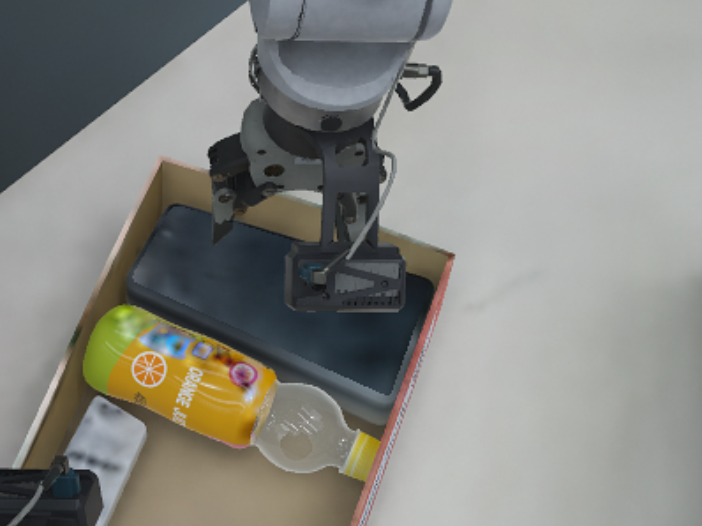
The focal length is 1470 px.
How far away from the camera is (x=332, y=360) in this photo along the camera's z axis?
1037mm

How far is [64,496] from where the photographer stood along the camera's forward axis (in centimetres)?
76.4

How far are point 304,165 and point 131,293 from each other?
0.23 m

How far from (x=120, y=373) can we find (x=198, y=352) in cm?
5.5

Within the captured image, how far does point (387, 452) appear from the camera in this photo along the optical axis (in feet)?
3.32

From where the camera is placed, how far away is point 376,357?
41.05 inches

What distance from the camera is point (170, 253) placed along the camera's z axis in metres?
1.07

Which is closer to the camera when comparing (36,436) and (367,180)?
(367,180)

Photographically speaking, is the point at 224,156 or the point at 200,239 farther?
the point at 200,239

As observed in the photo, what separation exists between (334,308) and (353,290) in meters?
0.01

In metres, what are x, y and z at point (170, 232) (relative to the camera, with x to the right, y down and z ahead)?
(-0.133, -0.023, 1.081)

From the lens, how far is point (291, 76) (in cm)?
80.7

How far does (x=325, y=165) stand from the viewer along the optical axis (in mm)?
838

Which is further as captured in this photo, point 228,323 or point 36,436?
point 228,323

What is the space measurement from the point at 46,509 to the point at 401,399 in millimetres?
307

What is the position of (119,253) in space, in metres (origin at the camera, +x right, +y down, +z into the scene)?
(-0.164, -0.007, 1.043)

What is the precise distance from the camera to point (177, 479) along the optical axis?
102.0cm
